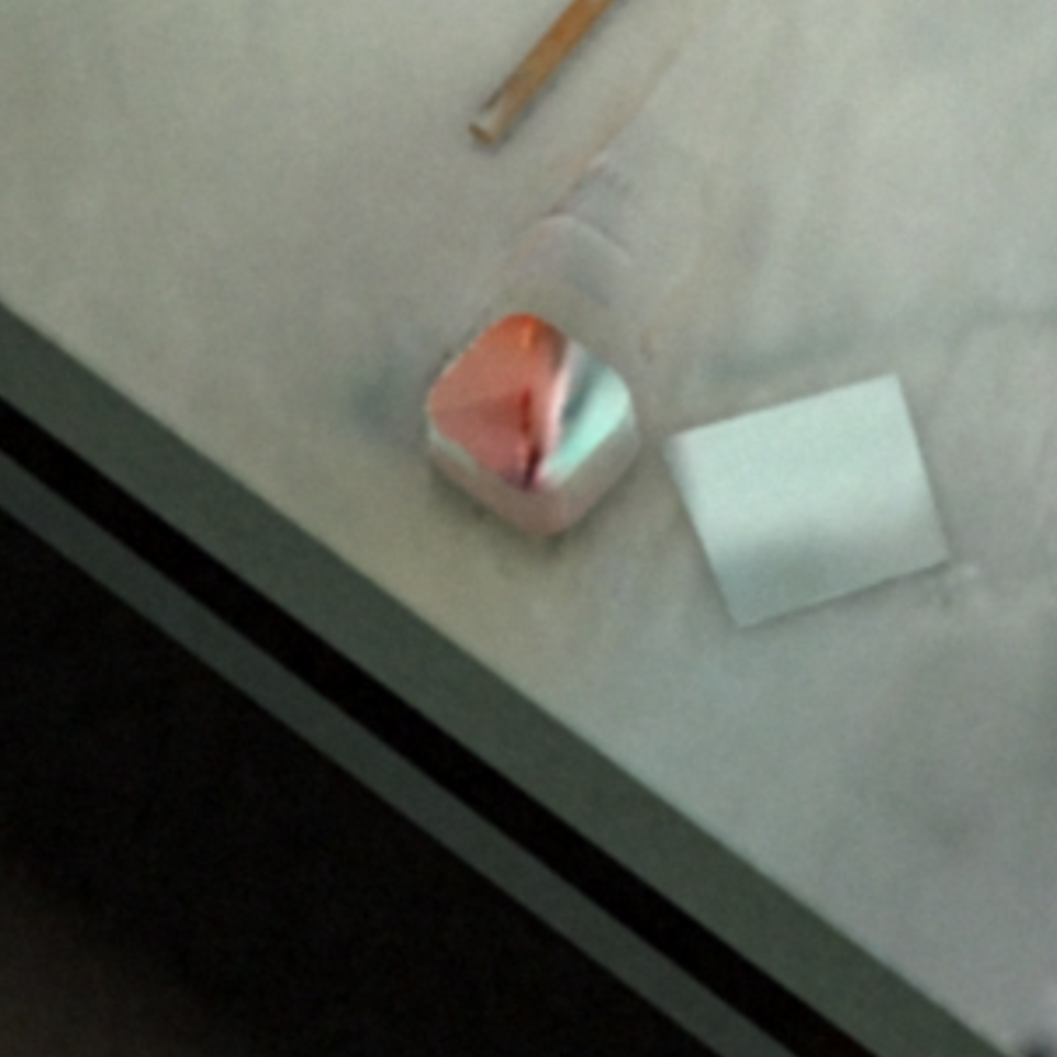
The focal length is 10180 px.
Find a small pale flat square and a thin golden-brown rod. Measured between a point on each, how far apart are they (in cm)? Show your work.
Small pale flat square: at (806, 526), depth: about 373.1 cm
Thin golden-brown rod: at (526, 85), depth: about 381.4 cm
Difference across the image: about 19.7 cm
Depth difference = 381.4 - 373.1 = 8.3 cm
Total distance = sqrt(difference across the image^2 + depth difference^2) = sqrt(19.7^2 + 8.3^2) = 21.4 cm
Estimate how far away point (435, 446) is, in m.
3.740
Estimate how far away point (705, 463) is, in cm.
374.6
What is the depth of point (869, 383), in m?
3.757
